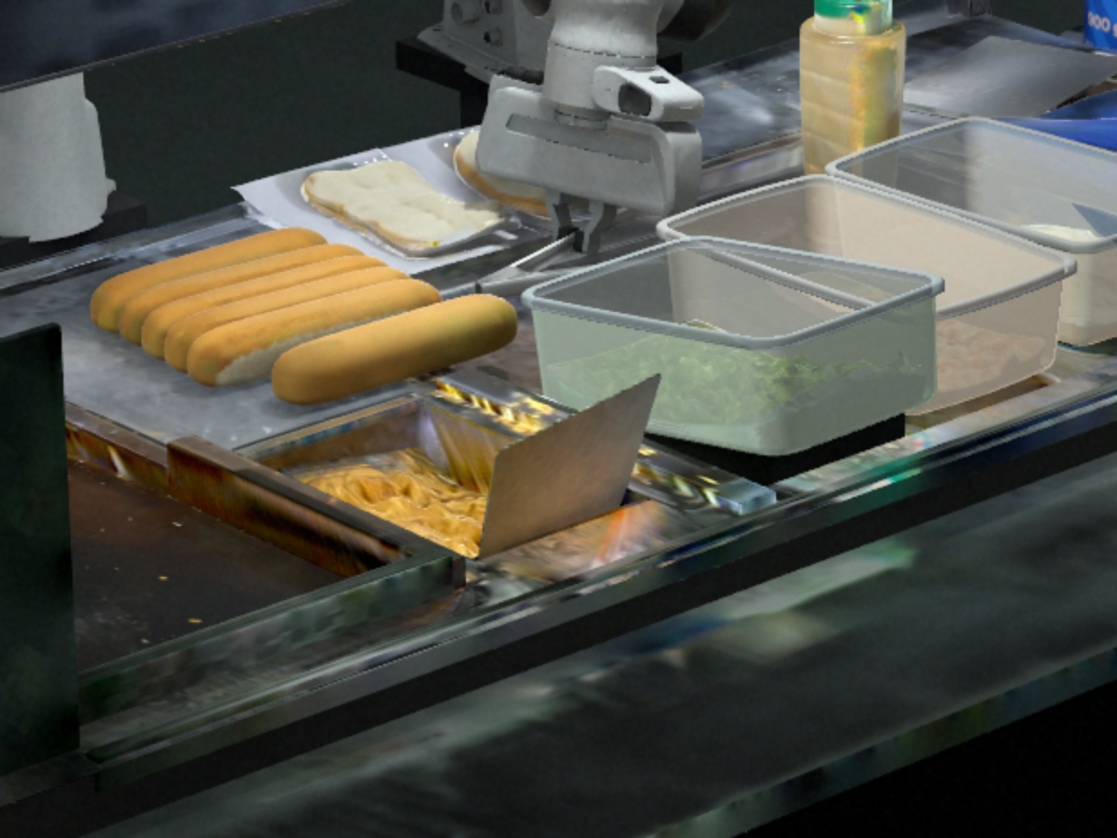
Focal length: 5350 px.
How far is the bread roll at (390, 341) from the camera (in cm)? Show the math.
True size ≈ 5.0 cm
Edge pixels: (384, 319), (402, 380)
Size in the image = √((402 - 384)² + (380 - 319)²) = 64 px
Depth = focal length × true size / size in the image = 5350 × 5.0 / 64 = 418.0 cm
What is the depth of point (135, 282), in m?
4.203
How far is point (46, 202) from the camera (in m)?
4.413
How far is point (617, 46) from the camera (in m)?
4.289
